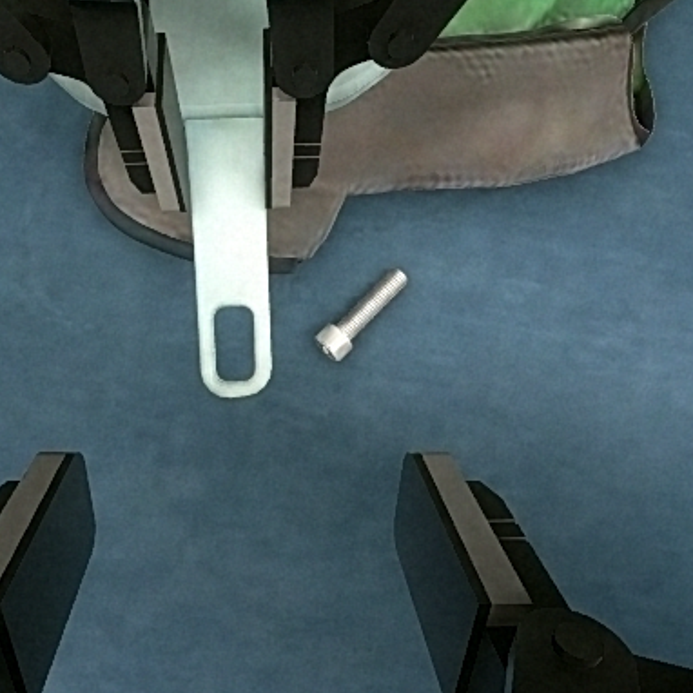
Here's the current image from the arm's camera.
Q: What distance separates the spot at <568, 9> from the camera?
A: 11.7 in
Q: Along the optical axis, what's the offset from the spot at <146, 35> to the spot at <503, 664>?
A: -2.2 in
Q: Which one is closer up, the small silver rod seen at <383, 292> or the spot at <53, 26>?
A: The spot at <53, 26>
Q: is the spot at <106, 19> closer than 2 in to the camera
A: No
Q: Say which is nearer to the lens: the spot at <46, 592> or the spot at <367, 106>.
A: The spot at <46, 592>
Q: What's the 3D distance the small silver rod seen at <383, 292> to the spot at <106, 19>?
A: 7.1 in
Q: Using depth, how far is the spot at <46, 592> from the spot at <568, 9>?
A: 12.4 in
